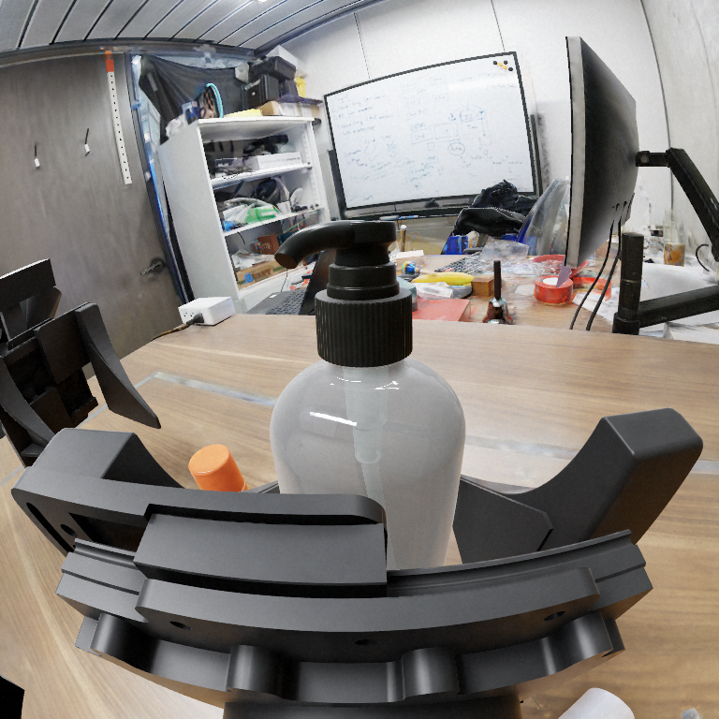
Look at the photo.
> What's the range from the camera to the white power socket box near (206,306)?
30.4 inches.
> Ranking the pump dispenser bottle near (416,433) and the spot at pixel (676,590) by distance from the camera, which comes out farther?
The spot at pixel (676,590).
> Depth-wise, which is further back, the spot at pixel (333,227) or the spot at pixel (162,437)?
The spot at pixel (162,437).
